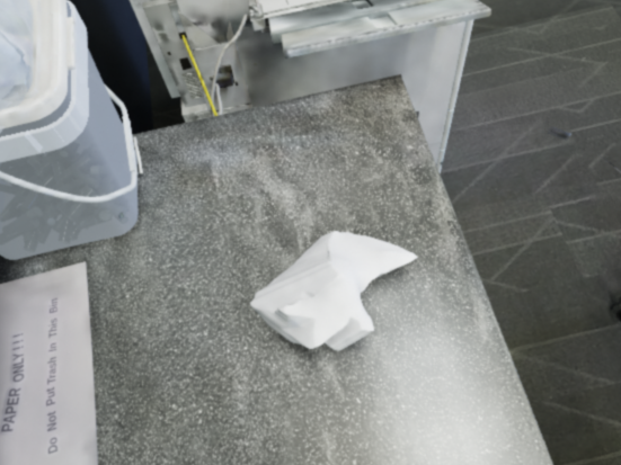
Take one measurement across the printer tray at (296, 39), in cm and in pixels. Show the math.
Actual size ~ 28.6 cm
Edge pixels: (282, 46), (483, 4)
Apparent size = sqrt((483 - 282)**2 + (46 - 4)**2) = 205 px
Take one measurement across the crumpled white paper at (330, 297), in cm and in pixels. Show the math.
Actual size ~ 16.6 cm
Edge pixels: (285, 337), (392, 244)
Apparent size = sqrt((392 - 285)**2 + (337 - 244)**2) = 142 px
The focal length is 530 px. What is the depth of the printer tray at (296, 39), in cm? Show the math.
Distance from the camera = focal length * actual size / apparent size = 530 * 28.6 / 205 = 73.9 cm
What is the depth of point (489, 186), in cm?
167.1
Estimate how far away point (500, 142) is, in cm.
173.8
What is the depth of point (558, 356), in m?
1.423
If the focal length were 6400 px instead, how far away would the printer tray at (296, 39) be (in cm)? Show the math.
Distance from the camera = focal length * actual size / apparent size = 6400 * 28.6 / 205 = 892.9 cm
